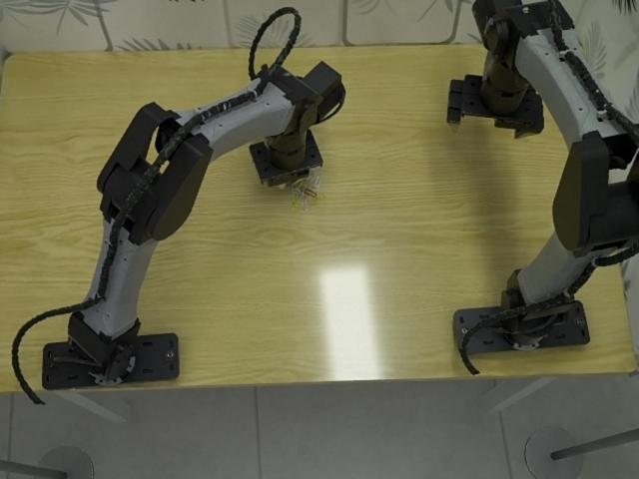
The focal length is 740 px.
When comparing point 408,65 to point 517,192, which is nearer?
point 517,192

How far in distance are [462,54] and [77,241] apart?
0.742 m

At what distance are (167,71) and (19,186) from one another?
0.320 meters

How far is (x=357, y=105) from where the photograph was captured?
129.3 cm

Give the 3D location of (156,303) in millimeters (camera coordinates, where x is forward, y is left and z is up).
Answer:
(1163, 256, -101)

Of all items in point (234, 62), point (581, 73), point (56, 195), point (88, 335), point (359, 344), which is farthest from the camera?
point (234, 62)

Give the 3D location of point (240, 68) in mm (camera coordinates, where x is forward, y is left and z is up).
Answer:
(1317, 141, 304)

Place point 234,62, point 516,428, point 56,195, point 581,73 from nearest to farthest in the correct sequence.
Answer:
point 581,73, point 56,195, point 234,62, point 516,428

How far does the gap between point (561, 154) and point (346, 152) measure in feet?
1.199

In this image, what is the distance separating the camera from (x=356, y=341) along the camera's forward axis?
1.145 metres

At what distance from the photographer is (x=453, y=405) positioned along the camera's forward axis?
1843 millimetres

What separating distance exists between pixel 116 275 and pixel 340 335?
391mm

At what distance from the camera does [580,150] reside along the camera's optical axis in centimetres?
72.8

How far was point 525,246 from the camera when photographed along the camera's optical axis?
3.949ft

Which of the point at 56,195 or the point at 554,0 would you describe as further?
the point at 56,195

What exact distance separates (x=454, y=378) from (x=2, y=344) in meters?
0.695

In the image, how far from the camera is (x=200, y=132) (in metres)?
0.815

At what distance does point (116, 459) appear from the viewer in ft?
5.871

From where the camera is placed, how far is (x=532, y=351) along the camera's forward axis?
1143mm

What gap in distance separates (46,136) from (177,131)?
57.9 cm

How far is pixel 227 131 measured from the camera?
845 millimetres

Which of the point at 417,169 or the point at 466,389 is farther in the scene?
the point at 466,389

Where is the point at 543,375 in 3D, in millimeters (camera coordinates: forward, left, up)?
(1138, -344, -209)
